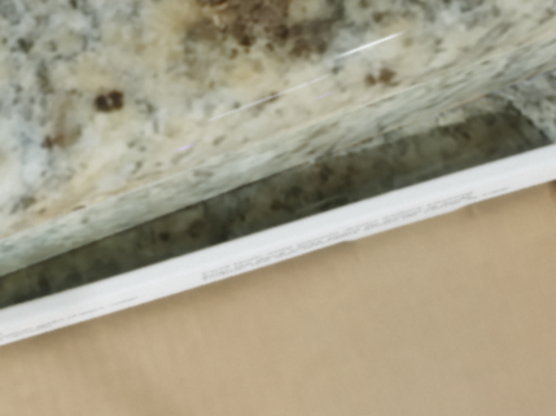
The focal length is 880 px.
How far is pixel (40, 16) located from pixel (452, 191) (inches)? A rough figure will do. Format: JSON
=> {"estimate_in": 6}
Pixel (18, 263): less than 7 in from camera? Format: JSON
=> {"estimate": false}
What's the z-distance of pixel (482, 79) from the camera (inches)? A rough figure will do. Format: JSON
=> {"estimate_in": 12}
So how far away from us is pixel (452, 191) in this picture (inches)? A rough figure will do. Format: JSON
=> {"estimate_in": 11}
Does pixel (241, 178) or pixel (40, 16) sit farther from the camera? Format: JSON
=> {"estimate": "pixel (241, 178)"}
Would you say pixel (315, 398) lies more than 9 in from where the camera is? Format: JSON
=> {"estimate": true}
What's the camera's distance to pixel (417, 403) (inches)? A rough figure will do. Format: JSON
=> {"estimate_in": 12}
I'd like to know the distance between pixel (315, 398) and pixel (241, 178). Report lengths in inches. A rough figure will do. Format: JSON
=> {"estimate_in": 3}
